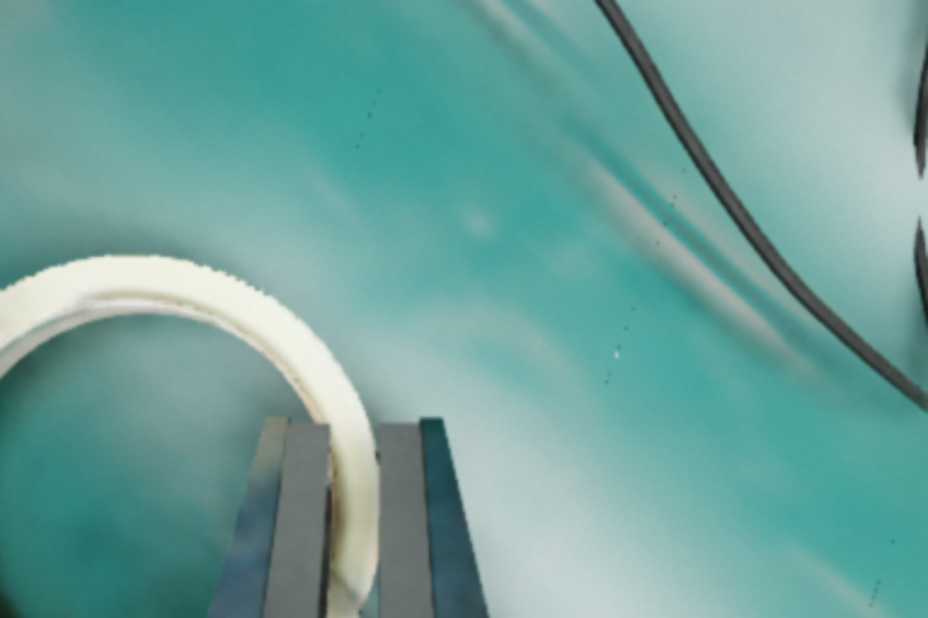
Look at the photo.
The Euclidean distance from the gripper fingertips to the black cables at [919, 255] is 0.133 m.
